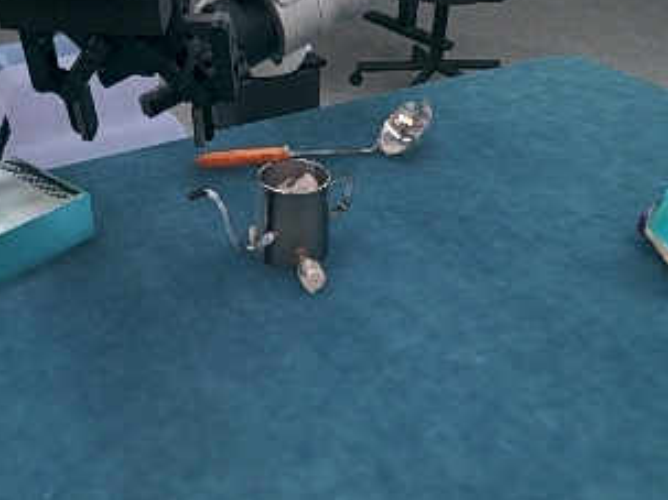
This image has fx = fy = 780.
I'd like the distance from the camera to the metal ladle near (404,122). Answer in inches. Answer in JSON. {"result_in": 36.9}
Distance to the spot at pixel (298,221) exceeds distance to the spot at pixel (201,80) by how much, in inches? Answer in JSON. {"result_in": 5.7}
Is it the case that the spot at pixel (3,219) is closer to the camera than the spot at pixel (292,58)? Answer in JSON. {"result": true}
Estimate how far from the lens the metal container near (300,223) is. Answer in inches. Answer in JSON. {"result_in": 26.6}
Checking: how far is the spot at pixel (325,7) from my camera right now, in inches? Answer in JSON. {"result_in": 30.4}
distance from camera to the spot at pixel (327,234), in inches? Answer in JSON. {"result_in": 27.8}
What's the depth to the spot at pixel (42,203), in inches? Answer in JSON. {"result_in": 27.1}
